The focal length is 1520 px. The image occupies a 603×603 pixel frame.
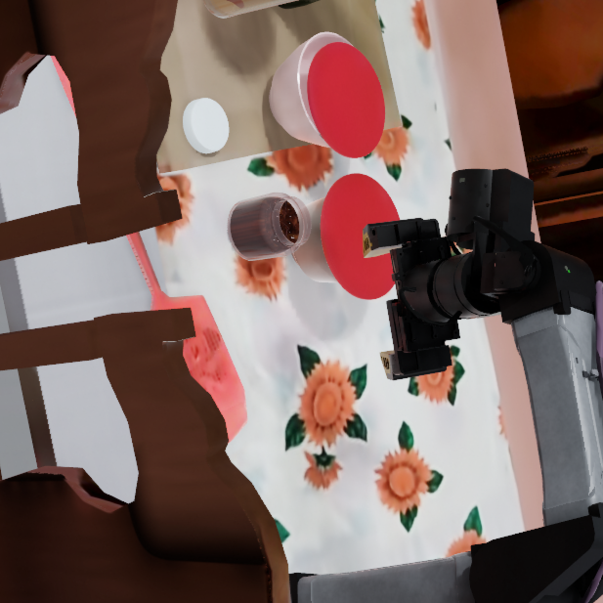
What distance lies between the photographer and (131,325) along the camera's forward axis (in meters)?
1.20

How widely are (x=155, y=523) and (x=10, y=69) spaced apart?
394mm

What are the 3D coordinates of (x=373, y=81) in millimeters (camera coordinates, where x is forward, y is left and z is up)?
(1667, -79, 241)

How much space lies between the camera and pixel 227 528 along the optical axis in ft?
3.79

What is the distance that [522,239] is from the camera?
132.8 centimetres

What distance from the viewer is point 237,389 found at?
1.56 metres

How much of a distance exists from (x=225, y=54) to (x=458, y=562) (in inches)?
24.72

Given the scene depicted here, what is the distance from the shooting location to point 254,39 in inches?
64.85

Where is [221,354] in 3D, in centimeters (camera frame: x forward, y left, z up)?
(154.9, 8.2, -5.4)

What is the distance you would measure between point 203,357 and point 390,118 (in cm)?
44.5

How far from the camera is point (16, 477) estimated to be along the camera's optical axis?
136.7cm

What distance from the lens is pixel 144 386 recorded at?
120.2cm

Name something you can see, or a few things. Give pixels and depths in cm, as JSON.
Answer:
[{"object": "small clear jar", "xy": [257, 222], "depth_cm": 154.8}, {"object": "red-lidded tub", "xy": [337, 102], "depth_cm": 161.6}, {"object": "white jar lid", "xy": [213, 119], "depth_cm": 156.7}, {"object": "wooden furniture", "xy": [555, 211], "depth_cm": 207.0}]

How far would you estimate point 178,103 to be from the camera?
1.55m

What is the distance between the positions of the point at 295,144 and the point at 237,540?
64.0 centimetres

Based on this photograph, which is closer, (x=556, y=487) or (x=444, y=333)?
(x=556, y=487)

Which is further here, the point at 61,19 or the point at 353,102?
the point at 353,102

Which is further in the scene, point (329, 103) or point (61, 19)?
point (329, 103)
